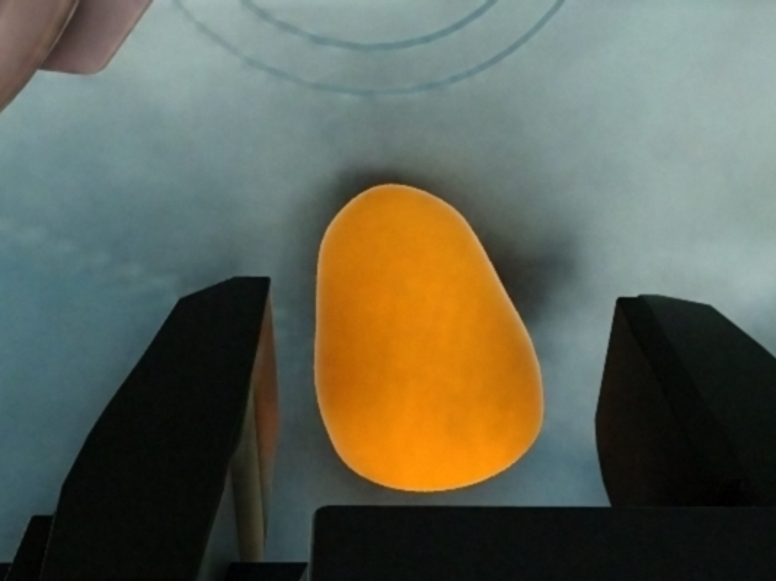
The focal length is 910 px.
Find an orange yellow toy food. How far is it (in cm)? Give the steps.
Position in the image: (457, 361)
Edges: (428, 194), (428, 490)
Span in pixels = 490 - 194 = 296 px
Real span ~ 3.9 cm
Depth = focal length * real span / span in pixels = 910 * 3.9 / 296 = 12.0 cm
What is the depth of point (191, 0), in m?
0.113
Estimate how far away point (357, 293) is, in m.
0.115
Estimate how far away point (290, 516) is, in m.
0.130
